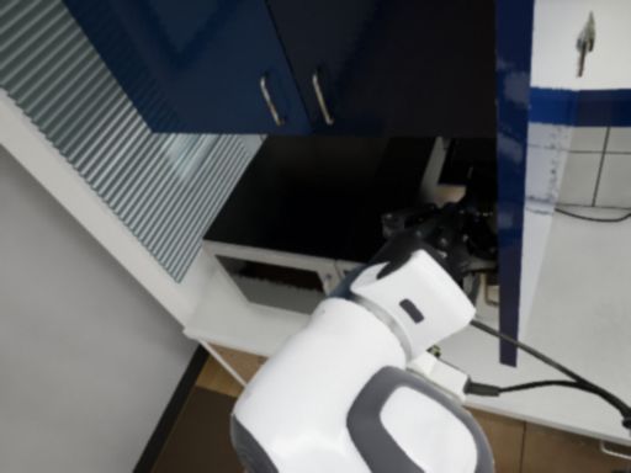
Checking: how far is point (238, 238) from my camera right now (feet)? Just the number.
3.9

Looking at this photo, would you say point (268, 208) is nearer to the camera than the cabinet door seen at (542, 68)? Write 1 for yes and 0 for no.
0

Guess how far point (367, 309) is from the lens. (Unit: feet) Just the number.
1.2

How far apart are the cabinet door seen at (542, 68) and point (480, 177) in real space, point to point (feet)? Just the number.
2.5

I want the one farther from the camera, point (141, 344) or point (11, 191).
point (141, 344)

Find the depth of point (266, 171). (Unit: feet) Just the number.
4.4

In this picture, how far from the camera is point (480, 177) (feet)? Just the number.
3.5

